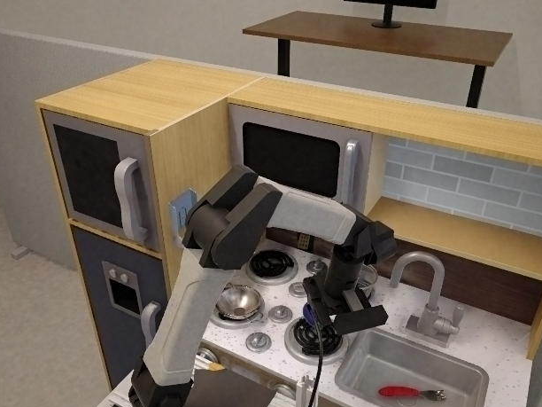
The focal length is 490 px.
Question: Estimate the true distance between the point at column 280, row 169 and the silver metal bowl seen at column 242, row 300. I need it in cm. Return JSON.
Answer: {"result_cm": 30.8}

Question: How far does the camera sit from the point at column 65, row 250, in cm? Return JSON.
Answer: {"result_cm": 211.5}

Question: From where this photo was taken, how far away is the fork seen at column 408, row 391, in cm? Return JSON.
Answer: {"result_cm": 98.7}

Question: Which is the closer of the two, the point at column 192, row 257 or the point at column 280, row 169? Return JSON.
Answer: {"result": "point at column 192, row 257"}

Question: So how far away from us is the silver metal bowl seen at column 242, row 300 in this picture, in cm? Return JSON.
Answer: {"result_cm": 110.3}

Question: Which has more distance from the camera: the tap spout seen at column 397, row 278 or the point at column 460, row 145? Return JSON.
Answer: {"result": "tap spout seen at column 397, row 278"}

